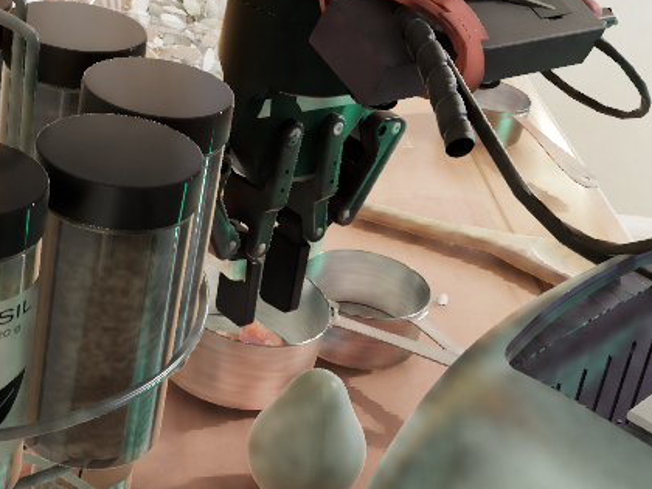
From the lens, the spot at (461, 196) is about 96.6 cm away.
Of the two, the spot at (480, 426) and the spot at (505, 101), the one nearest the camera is the spot at (480, 426).
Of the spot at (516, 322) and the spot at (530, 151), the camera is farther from the spot at (530, 151).
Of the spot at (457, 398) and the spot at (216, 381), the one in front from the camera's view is the spot at (457, 398).
